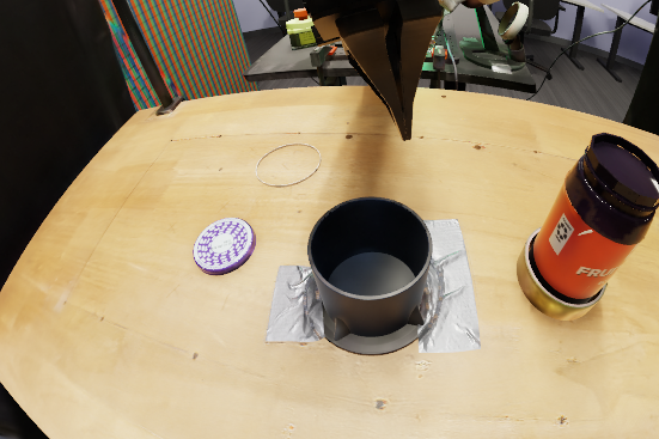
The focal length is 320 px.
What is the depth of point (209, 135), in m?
0.45
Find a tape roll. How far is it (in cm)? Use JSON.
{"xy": [565, 312], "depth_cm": 19.4}
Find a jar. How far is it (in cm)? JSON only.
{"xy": [610, 226], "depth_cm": 13.2}
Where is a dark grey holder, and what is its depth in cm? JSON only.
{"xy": [368, 309], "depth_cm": 18.8}
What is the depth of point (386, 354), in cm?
22.2
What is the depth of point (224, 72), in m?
1.30
